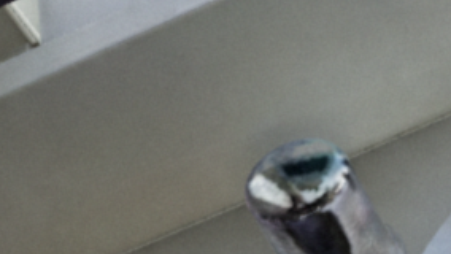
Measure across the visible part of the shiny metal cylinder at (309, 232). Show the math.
Physical size ≈ 4.1 cm
Edges: (273, 252), (371, 201)
Size in the image = sqrt((371 - 273)^2 + (252 - 201)^2) = 110 px
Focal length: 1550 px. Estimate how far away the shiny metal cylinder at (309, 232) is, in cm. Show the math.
Depth = focal length * physical size / size in the image = 1550 * 4.1 / 110 = 57.8 cm
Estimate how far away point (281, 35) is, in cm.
59.7
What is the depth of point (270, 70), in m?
0.608
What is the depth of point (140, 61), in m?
0.590
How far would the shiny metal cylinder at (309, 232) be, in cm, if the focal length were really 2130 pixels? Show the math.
Depth = focal length * physical size / size in the image = 2130 * 4.1 / 110 = 79.4 cm
